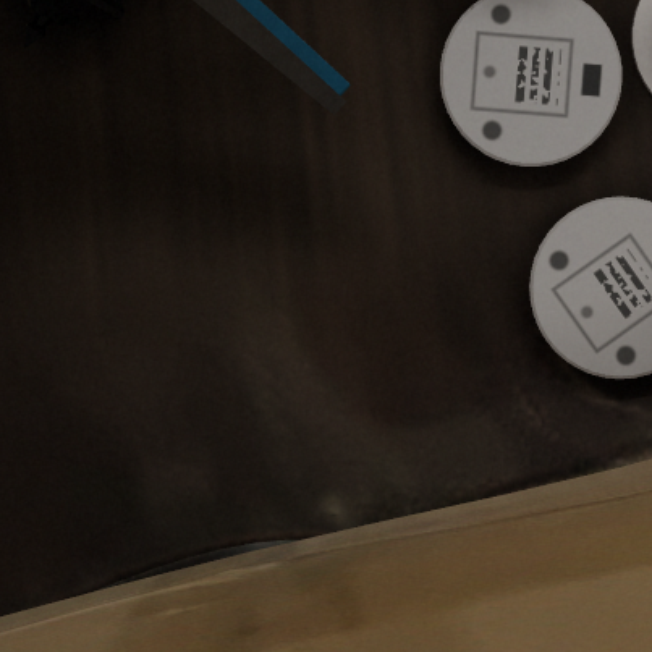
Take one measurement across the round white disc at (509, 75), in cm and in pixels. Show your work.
Physical span: about 3.9 cm
Endpoints: (440, 75), (620, 75)
Apparent span = 620 - 440 = 180 px
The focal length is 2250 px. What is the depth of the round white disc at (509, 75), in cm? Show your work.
Depth = focal length * physical span / apparent span = 2250 * 3.9 / 180 = 48.8 cm
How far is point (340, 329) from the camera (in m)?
0.486
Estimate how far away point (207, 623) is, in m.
0.282
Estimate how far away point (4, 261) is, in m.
0.481
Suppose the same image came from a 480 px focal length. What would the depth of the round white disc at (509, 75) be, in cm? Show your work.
Depth = focal length * physical span / apparent span = 480 * 3.9 / 180 = 10.4 cm
